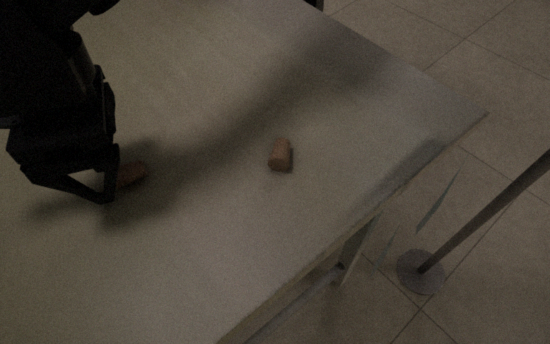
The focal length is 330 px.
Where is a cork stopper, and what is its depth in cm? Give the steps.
Position in the image: (280, 146)
Edge pixels: (278, 171), (280, 137)
Size in the image = sqrt((280 - 278)^2 + (171 - 137)^2) = 34 px
True size: about 3.7 cm
Depth = focal length * true size / size in the image = 330 * 3.7 / 34 = 35.9 cm
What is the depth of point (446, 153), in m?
0.372
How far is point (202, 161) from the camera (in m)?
0.360
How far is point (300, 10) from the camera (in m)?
0.509
